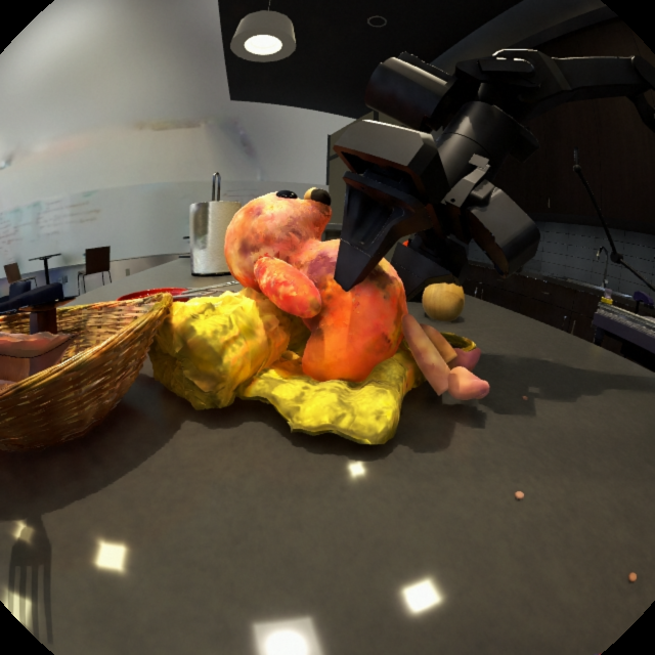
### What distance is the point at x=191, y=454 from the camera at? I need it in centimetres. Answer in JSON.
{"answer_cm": 14}

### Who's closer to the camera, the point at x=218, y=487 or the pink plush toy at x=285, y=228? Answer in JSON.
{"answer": "point at x=218, y=487"}

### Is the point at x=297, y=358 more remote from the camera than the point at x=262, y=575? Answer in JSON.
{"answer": true}

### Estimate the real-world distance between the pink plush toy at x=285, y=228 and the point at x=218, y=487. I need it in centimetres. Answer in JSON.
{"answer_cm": 17}

